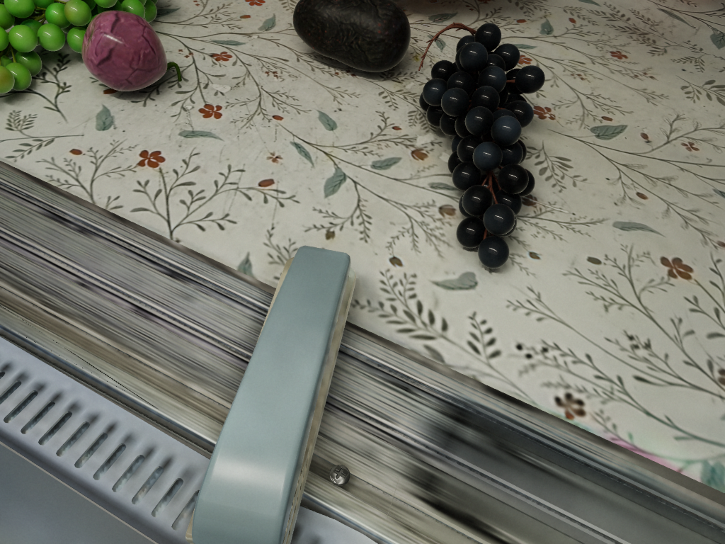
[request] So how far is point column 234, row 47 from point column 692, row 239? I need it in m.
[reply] 0.373 metres
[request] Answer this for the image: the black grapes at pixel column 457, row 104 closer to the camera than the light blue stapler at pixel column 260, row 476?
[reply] No
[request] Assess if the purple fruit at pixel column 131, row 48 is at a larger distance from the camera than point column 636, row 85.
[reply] No
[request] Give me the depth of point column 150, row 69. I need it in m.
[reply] 0.427 metres
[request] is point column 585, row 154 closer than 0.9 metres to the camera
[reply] Yes
